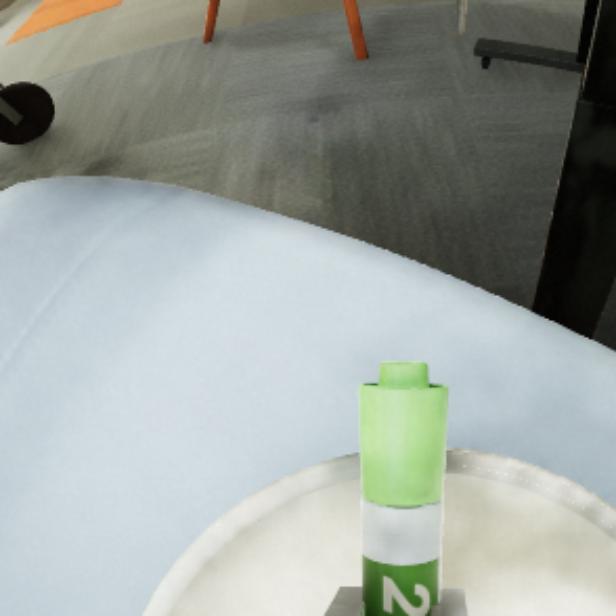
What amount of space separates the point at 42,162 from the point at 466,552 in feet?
5.503

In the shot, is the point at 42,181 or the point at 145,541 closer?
the point at 145,541

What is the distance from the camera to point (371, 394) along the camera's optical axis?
105mm

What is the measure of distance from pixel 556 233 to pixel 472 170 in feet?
2.149

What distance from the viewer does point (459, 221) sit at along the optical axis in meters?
1.080

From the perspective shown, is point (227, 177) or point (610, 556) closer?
point (610, 556)

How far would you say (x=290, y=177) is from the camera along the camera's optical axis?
1244mm

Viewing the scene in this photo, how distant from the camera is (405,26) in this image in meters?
1.634

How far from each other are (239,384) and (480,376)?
0.283 ft

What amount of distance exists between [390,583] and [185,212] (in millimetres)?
207

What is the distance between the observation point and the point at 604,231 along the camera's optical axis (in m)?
0.521

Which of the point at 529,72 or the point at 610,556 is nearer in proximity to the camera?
the point at 610,556

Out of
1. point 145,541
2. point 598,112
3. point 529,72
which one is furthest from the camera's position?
point 529,72

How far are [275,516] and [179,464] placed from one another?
8.0 centimetres

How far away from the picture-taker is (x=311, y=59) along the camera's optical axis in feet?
5.152

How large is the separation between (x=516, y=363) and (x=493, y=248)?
876 millimetres

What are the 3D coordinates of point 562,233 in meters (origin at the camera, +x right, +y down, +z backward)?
(0.255, -0.082, -0.548)

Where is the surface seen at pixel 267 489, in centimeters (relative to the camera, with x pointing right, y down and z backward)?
(-1.0, 3.9, -12.3)

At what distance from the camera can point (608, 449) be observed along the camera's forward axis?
170mm

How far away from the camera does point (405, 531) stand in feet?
0.331

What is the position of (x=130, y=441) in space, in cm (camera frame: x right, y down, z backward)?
(-6.6, 4.6, -20.2)

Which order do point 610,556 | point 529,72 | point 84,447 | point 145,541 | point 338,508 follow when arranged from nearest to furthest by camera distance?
point 610,556, point 338,508, point 145,541, point 84,447, point 529,72

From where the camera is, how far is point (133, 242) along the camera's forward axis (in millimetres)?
251
